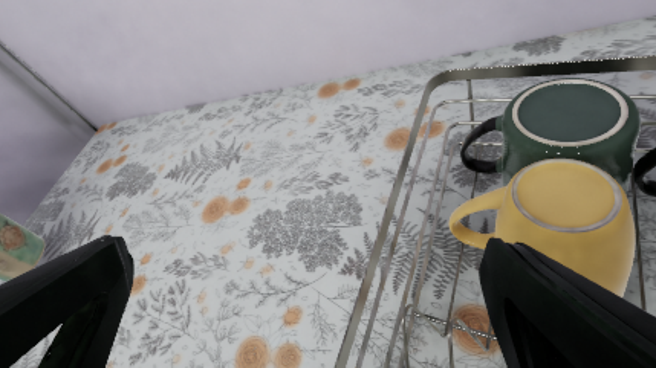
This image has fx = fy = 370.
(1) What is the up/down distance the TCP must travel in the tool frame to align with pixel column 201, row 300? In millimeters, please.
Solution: 303 down
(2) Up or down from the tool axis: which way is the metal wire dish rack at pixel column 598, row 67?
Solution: down
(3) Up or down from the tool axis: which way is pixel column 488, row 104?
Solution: down
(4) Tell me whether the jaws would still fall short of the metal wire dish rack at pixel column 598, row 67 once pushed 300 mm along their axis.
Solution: No.
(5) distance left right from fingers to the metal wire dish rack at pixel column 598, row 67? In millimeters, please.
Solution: 227 right
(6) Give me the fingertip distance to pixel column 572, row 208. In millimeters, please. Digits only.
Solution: 198
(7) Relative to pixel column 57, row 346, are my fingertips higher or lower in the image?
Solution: Higher.
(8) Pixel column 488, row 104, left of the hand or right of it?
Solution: right
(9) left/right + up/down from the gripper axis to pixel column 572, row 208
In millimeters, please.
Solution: 150 right and 64 down
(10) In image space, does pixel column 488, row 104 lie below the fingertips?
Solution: No.
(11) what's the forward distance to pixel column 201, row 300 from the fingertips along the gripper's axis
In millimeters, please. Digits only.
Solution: 225
